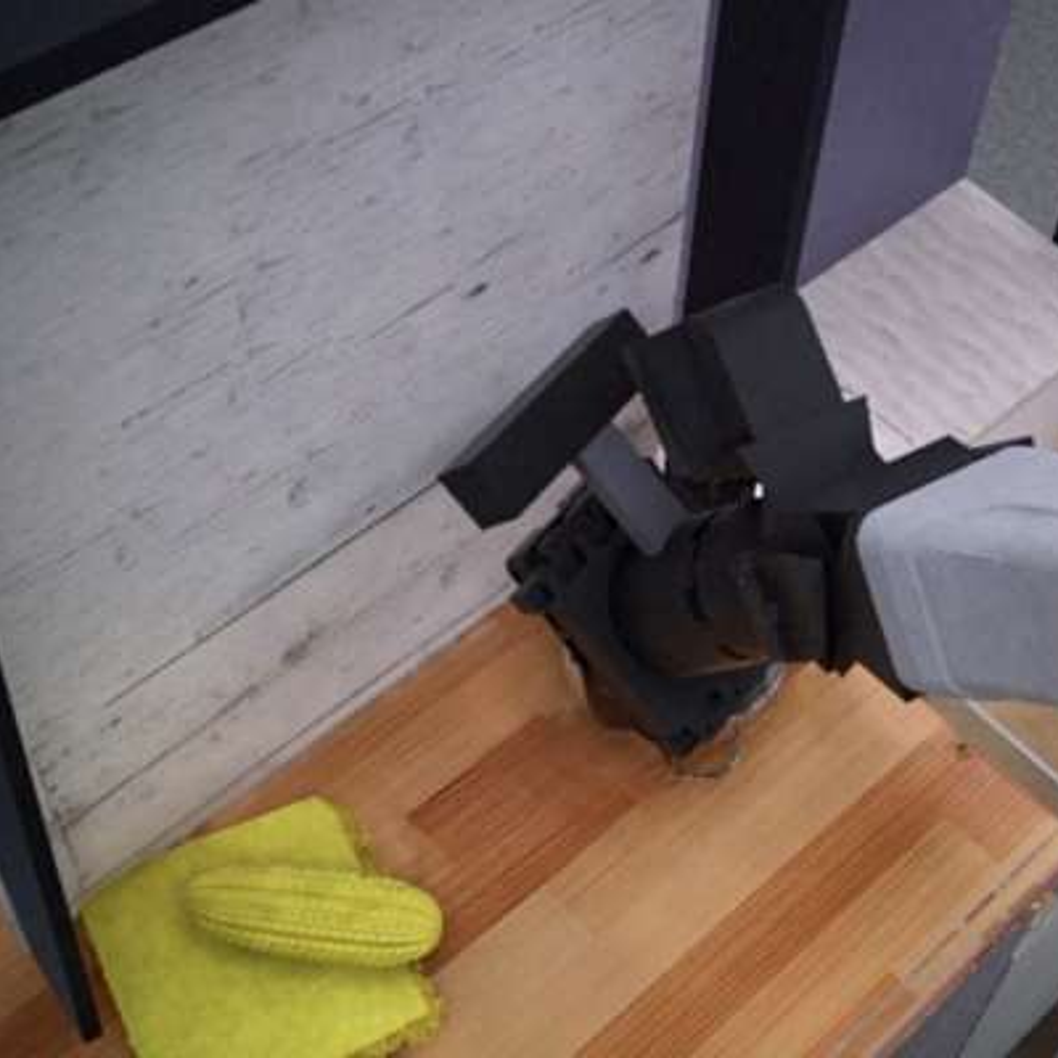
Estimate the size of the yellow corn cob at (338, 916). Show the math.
Physical span ≈ 9.9 cm
Edges: (182, 898), (441, 929)
Apparent span = √((441 - 182)² + (929 - 898)²) = 261 px
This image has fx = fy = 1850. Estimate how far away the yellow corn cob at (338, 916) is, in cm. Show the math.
Distance from the camera = focal length · physical span / apparent span = 1850 · 9.9 / 261 = 70.2 cm
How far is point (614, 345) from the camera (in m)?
0.660
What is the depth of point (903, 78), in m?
0.928
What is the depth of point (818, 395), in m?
0.594
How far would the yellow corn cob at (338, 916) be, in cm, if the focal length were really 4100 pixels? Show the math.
Distance from the camera = focal length · physical span / apparent span = 4100 · 9.9 / 261 = 155.5 cm
